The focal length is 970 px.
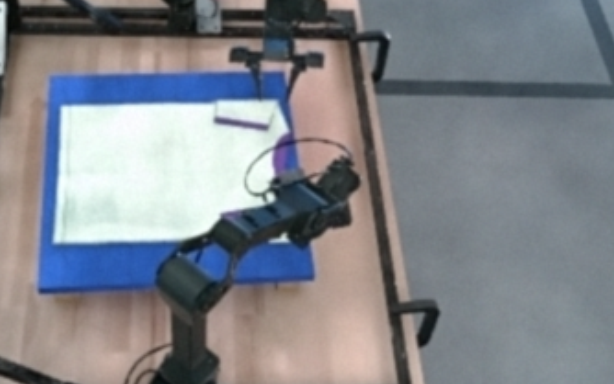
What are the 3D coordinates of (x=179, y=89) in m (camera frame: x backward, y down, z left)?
(-1.889, -0.201, 0.250)

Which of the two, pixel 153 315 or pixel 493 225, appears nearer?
pixel 153 315

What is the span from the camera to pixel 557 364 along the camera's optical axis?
2.66 metres

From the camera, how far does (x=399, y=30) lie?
3426mm

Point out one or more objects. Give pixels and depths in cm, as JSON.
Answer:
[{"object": "board", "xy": [76, 271], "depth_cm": 161.4}]

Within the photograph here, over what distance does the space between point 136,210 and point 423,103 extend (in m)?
1.70

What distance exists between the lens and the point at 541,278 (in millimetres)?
2832

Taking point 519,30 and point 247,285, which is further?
point 519,30

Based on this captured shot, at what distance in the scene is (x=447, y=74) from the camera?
3.31 m

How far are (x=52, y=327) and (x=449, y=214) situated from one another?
1573 millimetres

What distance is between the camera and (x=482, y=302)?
276.3 cm

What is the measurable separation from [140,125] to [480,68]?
1804 millimetres

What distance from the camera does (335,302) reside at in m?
1.73

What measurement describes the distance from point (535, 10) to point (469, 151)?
774 mm

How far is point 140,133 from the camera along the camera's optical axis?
180.5cm

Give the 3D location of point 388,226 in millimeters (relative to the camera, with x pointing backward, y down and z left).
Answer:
(-1840, 66, -155)

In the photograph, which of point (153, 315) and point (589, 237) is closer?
point (153, 315)

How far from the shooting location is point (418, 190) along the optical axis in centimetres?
299.0
